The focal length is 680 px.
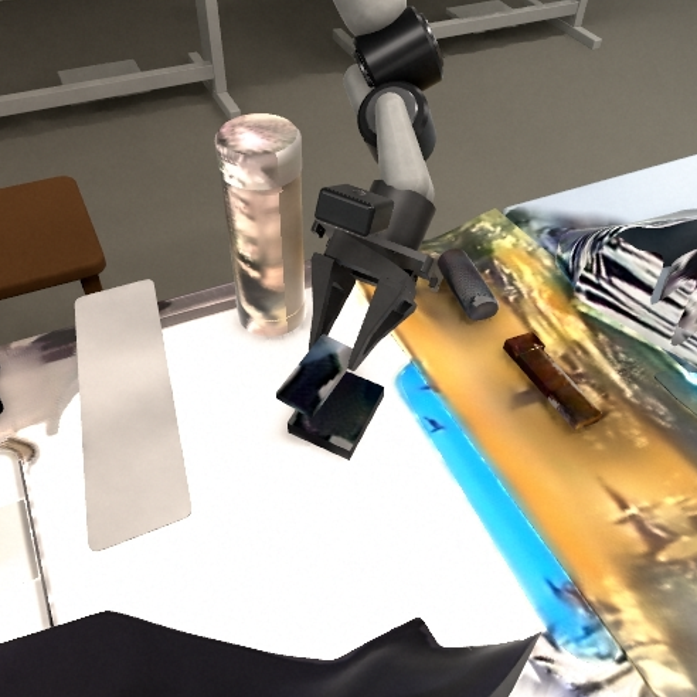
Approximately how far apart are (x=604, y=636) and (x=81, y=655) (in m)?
0.347

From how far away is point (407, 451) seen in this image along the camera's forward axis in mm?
560

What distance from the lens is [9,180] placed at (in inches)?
84.27

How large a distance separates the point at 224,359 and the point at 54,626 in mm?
261

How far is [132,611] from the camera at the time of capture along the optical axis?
1.516ft

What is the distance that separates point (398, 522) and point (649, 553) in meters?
0.194

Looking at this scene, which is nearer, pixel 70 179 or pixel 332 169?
pixel 70 179

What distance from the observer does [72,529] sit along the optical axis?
19.85 inches

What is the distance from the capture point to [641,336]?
2.146ft

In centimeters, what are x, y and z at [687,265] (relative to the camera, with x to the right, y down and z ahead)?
(33.6, -8.2, 67.4)

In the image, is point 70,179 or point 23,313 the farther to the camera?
point 23,313

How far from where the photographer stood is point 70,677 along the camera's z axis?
1.377 ft

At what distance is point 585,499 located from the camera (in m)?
0.545

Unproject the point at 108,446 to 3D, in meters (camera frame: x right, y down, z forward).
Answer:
(-0.195, 0.080, 0.553)

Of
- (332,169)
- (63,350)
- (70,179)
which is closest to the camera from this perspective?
(63,350)

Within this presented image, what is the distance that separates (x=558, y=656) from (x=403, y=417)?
222 mm

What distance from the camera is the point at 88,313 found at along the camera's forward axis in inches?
25.97
